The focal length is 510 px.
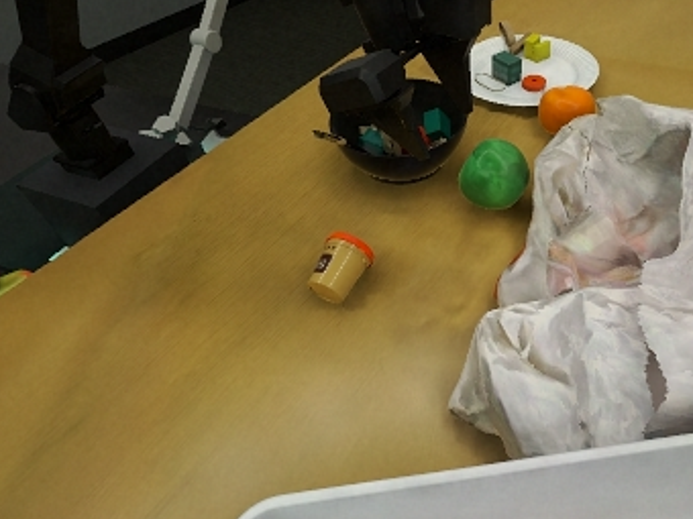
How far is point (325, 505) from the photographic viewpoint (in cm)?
25.4

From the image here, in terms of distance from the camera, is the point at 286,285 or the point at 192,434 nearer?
the point at 192,434

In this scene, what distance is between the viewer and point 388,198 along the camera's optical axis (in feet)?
2.01

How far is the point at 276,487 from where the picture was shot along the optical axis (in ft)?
1.40

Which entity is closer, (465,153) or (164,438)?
(164,438)

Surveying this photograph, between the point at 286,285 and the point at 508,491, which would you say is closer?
the point at 508,491

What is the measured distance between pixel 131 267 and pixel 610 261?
1.663 ft

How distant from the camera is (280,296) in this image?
1.801 ft

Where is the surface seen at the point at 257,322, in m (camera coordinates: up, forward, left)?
(-0.056, 0.533, 0.073)

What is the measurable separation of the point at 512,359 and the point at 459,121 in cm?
36.3

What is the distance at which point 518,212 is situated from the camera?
551 millimetres

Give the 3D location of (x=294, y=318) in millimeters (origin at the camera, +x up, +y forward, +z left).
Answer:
(-53, 526, 39)

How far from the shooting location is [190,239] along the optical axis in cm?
63.4

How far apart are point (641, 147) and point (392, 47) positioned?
29.0 cm

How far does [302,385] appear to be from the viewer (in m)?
0.48

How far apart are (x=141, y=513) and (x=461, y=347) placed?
0.27 metres

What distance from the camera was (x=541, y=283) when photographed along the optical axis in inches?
17.55
